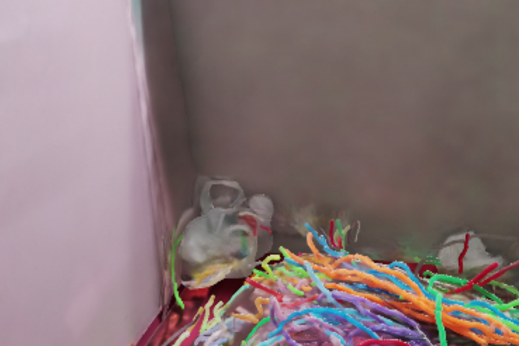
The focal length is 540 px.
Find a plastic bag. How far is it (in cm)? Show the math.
Location: (222, 252)
Edges: (225, 181), (225, 278)
Size in the image = 278 − 181 = 97 px
Physical size ≈ 15.5 cm
Depth = focal length × physical size / size in the image = 540 × 15.5 / 97 = 86.3 cm
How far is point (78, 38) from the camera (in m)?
0.616
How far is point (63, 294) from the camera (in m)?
0.625
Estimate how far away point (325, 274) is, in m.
0.662
